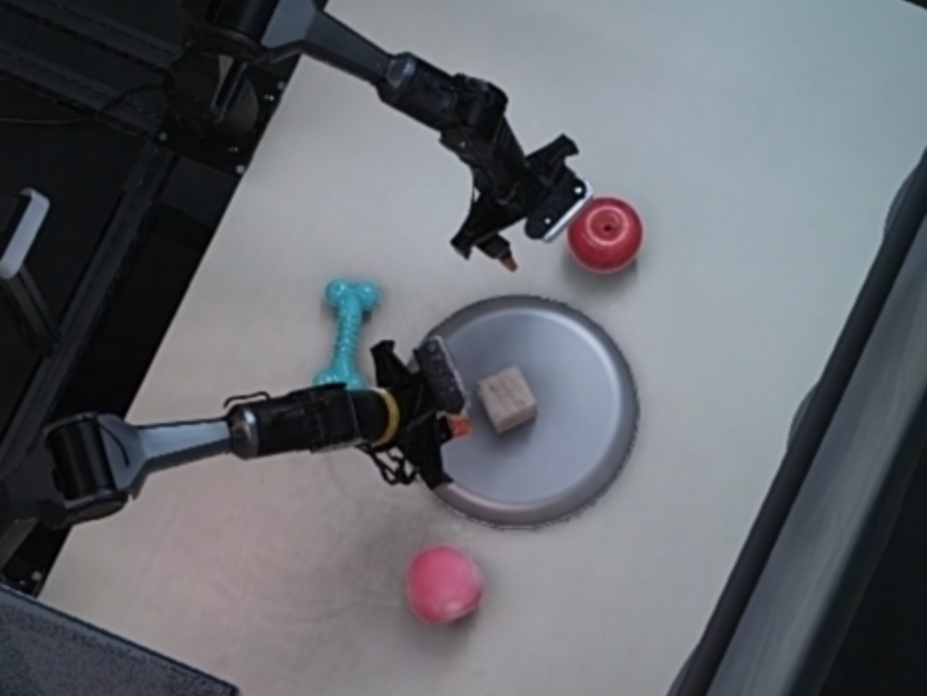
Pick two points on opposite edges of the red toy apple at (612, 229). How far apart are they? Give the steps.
Actual size ≈ 7.9 cm
Opposite edges: (580, 262), (633, 209)
Apparent size = √((633 - 580)² + (262 - 209)²) = 75 px
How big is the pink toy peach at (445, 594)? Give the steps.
Actual size ≈ 8.0 cm
Opposite edges: (445, 546), (445, 622)
Apparent size = 622 - 546 = 76 px
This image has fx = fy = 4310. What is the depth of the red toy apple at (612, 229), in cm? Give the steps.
Distance = focal length · actual size / apparent size = 4310 · 7.9 / 75 = 454.0 cm
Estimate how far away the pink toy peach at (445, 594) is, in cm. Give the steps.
Distance = focal length · actual size / apparent size = 4310 · 8.0 / 76 = 453.7 cm
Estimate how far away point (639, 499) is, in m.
4.566
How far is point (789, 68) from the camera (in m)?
4.657
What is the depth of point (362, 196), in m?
4.681
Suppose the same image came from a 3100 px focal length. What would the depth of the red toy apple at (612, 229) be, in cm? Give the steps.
Distance = focal length · actual size / apparent size = 3100 · 7.9 / 75 = 326.5 cm
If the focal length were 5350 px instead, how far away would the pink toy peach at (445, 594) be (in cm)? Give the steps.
Distance = focal length · actual size / apparent size = 5350 · 8.0 / 76 = 563.2 cm
